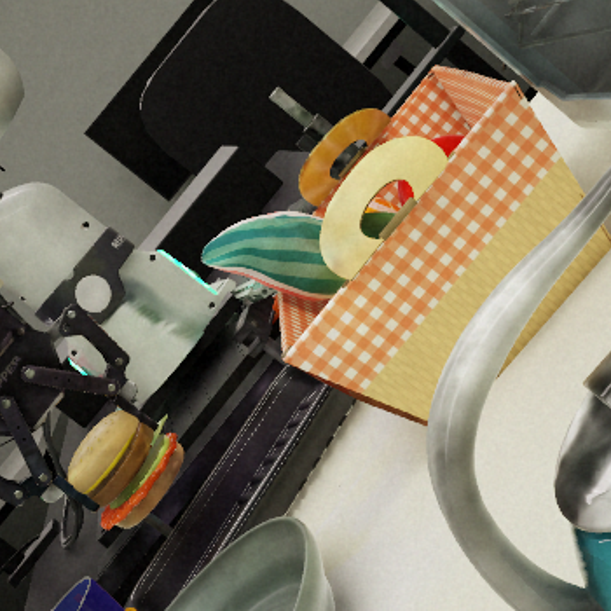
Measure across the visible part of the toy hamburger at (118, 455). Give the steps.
Physical size: about 7.0 cm
Opposite edges: (92, 429), (162, 499)
Size in pixels = sqrt((162 - 92)^2 + (499 - 429)^2) = 99 px
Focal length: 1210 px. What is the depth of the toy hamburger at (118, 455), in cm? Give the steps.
Distance = focal length * physical size / size in pixels = 1210 * 7.0 / 99 = 85.6 cm
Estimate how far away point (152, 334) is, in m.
1.189
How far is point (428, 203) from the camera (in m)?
0.597
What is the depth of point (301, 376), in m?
0.935
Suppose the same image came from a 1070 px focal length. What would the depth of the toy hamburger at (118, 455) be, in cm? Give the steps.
Distance = focal length * physical size / size in pixels = 1070 * 7.0 / 99 = 75.7 cm
